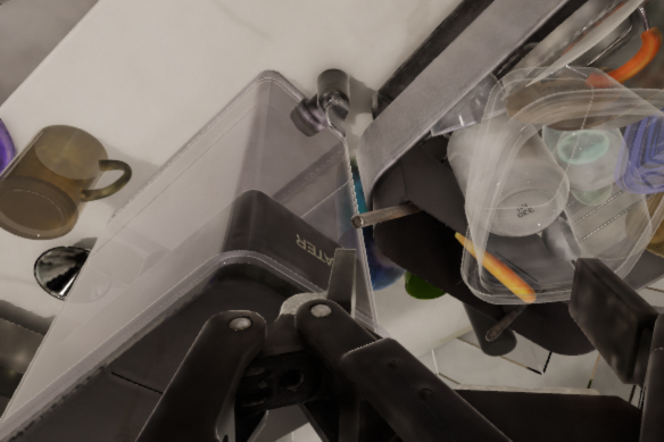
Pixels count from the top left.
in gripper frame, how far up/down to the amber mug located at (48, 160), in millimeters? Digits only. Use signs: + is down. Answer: +16
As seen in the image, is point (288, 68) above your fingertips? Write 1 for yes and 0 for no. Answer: 1
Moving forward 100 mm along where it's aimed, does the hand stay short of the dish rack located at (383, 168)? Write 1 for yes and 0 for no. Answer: 1
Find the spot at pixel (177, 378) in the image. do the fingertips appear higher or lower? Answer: higher
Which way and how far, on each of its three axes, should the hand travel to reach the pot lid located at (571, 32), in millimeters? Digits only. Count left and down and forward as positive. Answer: (-82, -86, +121)
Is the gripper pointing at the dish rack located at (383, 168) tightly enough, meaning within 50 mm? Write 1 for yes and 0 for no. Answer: 1
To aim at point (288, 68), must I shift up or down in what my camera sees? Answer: up
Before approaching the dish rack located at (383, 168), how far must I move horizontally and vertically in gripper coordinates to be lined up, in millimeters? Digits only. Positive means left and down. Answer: (+22, +10)
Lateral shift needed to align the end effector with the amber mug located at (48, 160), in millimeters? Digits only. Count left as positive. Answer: +310
